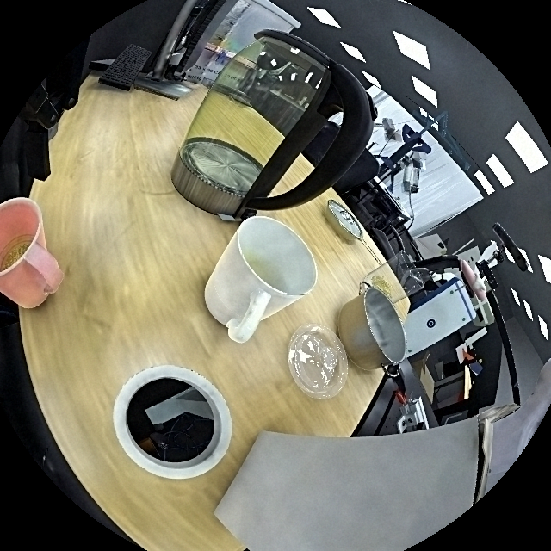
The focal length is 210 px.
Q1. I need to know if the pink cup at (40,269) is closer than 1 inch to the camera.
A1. no

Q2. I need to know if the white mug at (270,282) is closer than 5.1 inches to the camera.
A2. no

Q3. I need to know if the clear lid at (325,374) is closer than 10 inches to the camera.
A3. yes

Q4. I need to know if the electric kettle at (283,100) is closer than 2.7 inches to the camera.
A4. no

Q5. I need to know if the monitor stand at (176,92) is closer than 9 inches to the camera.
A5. no

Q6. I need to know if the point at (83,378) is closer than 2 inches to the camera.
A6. no

